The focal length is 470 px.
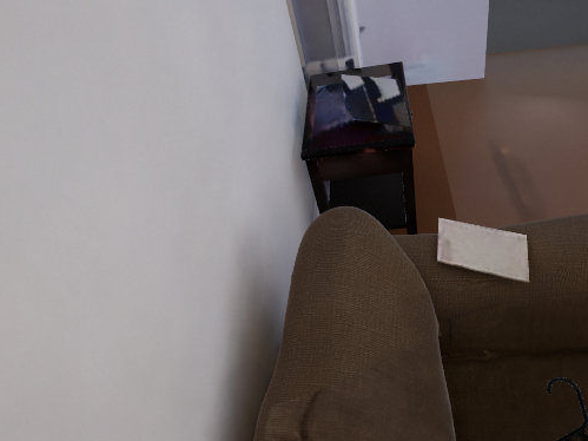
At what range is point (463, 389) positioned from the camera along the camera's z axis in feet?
3.71

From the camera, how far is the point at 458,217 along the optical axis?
2106 millimetres

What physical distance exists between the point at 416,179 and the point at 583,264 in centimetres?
135.7

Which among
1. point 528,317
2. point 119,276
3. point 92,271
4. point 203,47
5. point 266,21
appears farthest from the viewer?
point 266,21

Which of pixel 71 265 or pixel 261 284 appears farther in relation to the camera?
pixel 261 284

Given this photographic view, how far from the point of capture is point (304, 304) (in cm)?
91.3

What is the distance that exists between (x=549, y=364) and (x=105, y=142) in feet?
3.60

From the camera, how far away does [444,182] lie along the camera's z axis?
7.476 ft

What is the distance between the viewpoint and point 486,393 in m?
1.11

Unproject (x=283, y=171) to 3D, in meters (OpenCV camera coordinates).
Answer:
(-0.033, -0.167, 1.591)

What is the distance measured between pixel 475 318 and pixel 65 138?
92.8 cm

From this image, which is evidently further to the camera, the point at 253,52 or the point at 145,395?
the point at 253,52

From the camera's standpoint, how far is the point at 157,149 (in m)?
0.75

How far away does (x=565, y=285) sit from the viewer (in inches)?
40.24

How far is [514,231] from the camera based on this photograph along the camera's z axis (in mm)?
1080

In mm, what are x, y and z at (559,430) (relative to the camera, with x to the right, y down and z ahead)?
(581, 459, 1009)

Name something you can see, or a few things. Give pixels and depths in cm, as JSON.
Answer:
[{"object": "white rectangular slab", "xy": [489, 252], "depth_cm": 103.9}]

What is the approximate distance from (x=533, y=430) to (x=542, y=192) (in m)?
1.36
